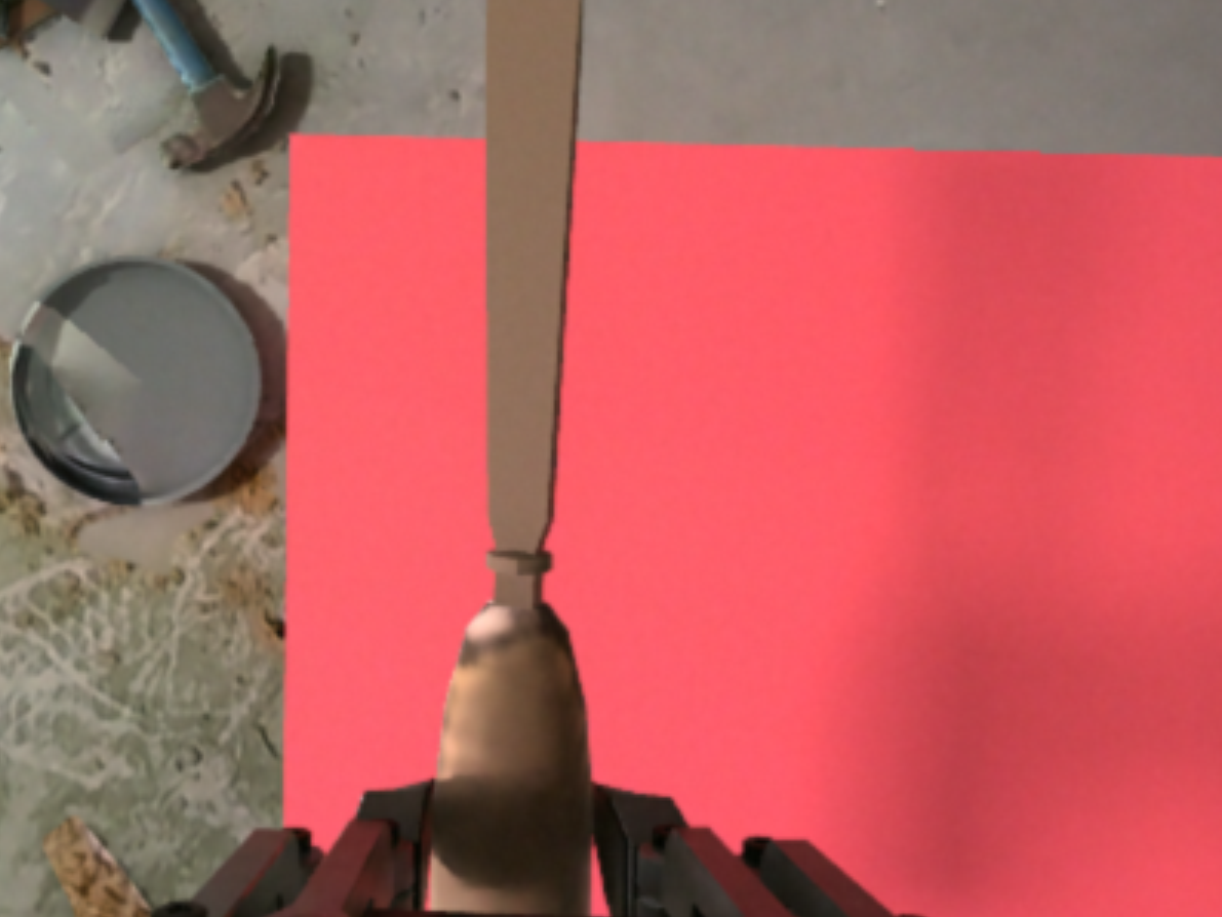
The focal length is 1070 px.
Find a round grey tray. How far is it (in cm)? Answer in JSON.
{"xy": [161, 346], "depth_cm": 76.8}
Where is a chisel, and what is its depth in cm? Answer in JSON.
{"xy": [527, 832], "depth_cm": 19.8}
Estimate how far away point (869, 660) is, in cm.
31.3
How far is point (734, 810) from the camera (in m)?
0.32
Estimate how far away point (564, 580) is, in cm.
31.2
